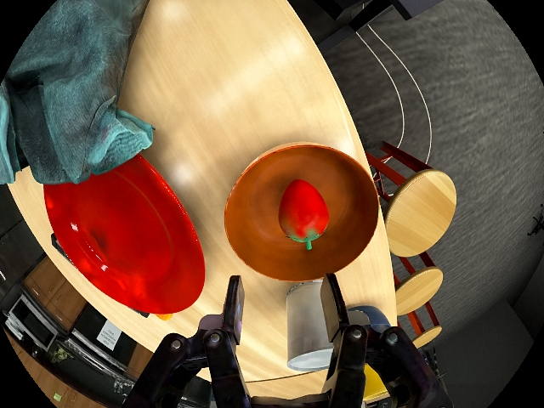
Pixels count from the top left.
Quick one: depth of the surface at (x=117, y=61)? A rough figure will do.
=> 10 cm
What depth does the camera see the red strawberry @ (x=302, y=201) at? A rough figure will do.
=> 14 cm
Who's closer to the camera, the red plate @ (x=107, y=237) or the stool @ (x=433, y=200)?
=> the red plate
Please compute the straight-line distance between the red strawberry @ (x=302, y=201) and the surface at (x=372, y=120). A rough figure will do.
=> 114 cm
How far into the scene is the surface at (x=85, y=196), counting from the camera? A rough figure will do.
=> 18 cm
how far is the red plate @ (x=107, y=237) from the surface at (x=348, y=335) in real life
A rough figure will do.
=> 28 cm
